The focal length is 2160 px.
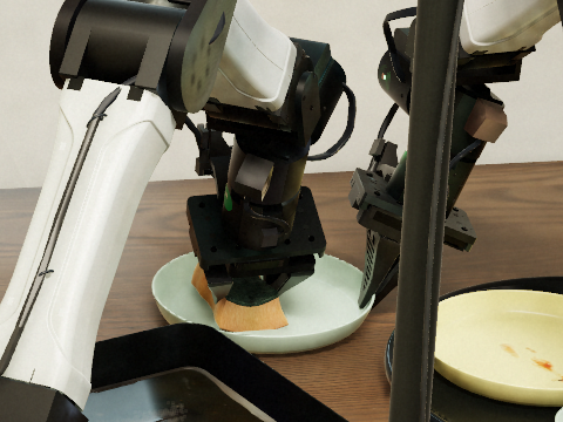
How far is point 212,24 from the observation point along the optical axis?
4.440ft

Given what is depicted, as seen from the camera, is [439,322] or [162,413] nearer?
[162,413]

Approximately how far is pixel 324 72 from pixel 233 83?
18.8 centimetres

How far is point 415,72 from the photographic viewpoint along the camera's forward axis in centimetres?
122.7

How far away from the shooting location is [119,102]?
4.326 ft

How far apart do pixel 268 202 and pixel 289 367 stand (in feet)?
0.47

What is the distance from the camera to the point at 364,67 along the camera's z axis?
2.08 metres

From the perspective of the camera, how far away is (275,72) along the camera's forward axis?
1533 mm

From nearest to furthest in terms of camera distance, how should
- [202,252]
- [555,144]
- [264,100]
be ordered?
[264,100]
[202,252]
[555,144]

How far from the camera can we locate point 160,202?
6.620ft

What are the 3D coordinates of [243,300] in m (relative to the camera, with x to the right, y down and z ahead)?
(-0.031, 0.073, 1.751)

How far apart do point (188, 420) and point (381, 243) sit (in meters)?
0.25

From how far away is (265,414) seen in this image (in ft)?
5.28

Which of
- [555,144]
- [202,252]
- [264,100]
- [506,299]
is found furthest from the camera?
[555,144]

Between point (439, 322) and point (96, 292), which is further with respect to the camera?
point (439, 322)

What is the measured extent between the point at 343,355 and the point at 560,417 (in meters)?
0.21

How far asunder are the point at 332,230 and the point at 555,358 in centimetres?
31.5

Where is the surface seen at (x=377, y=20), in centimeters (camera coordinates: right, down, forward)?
(9.1, -18.2, 206.8)

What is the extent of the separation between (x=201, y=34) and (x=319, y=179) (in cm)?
76.5

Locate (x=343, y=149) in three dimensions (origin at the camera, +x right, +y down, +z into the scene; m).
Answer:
(0.060, -0.060, 2.110)

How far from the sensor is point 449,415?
64.46 inches

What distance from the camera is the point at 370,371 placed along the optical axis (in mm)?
1708
